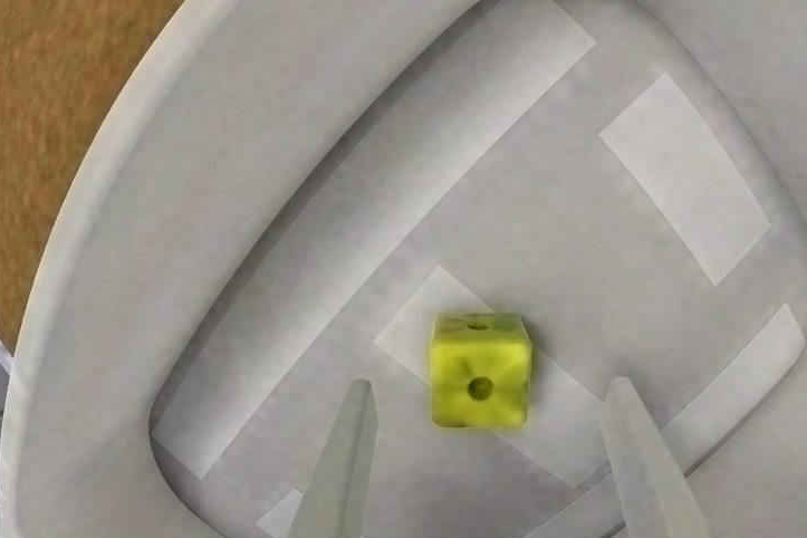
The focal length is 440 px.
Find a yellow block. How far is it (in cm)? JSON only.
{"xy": [473, 374], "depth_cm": 14.8}
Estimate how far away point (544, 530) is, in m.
0.21
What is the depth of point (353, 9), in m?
0.09
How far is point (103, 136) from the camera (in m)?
0.06
